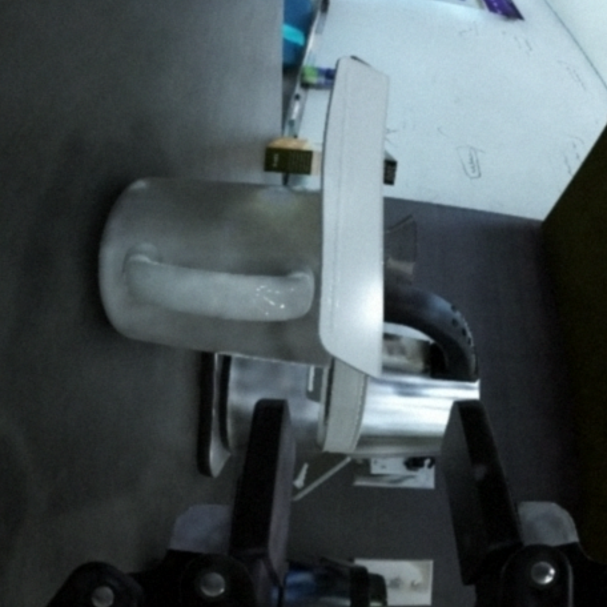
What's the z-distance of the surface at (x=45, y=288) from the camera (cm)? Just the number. 12.6
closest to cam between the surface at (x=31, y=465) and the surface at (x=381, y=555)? surface at (x=31, y=465)
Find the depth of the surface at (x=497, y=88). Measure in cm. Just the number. 124.4
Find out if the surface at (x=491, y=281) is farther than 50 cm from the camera Yes
